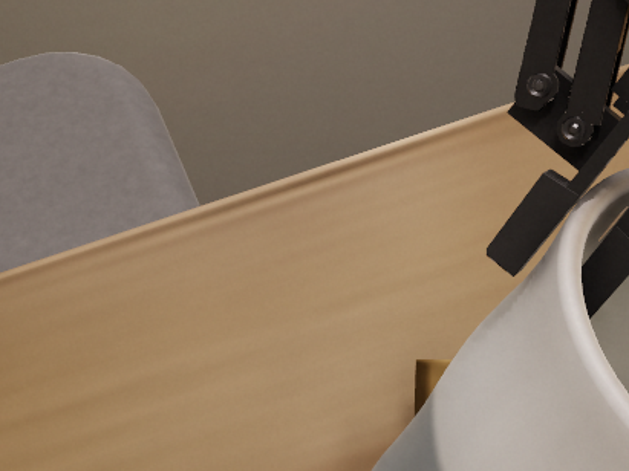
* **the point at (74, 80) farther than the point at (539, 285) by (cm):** 102.1
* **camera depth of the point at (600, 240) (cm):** 56.8
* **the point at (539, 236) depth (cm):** 54.6
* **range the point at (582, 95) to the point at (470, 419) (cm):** 6.4
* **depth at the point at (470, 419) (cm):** 55.2
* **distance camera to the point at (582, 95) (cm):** 54.3
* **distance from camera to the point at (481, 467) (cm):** 54.7
